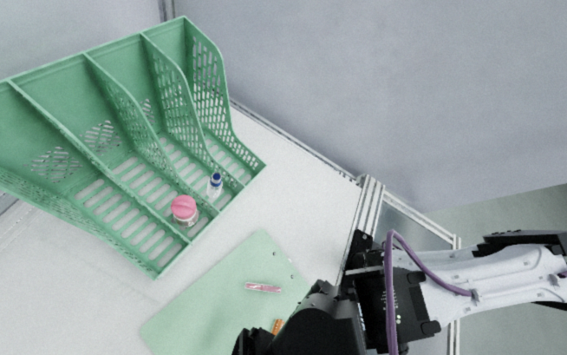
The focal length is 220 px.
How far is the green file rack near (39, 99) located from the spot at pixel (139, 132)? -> The distance is about 4.8 in.
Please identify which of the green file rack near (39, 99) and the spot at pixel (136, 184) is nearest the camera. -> Pretty sure it's the green file rack near (39, 99).
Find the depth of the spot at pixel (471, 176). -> The spot at pixel (471, 176) sits about 23.4 in away.
